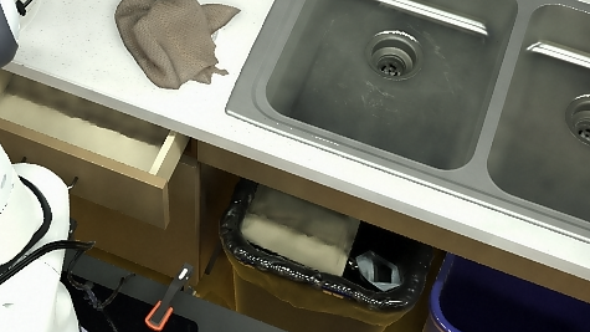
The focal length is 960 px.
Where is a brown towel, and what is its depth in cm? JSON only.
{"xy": [155, 41], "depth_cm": 159.9}
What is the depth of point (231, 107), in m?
1.588
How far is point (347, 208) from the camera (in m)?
1.657
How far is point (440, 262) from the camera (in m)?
2.381
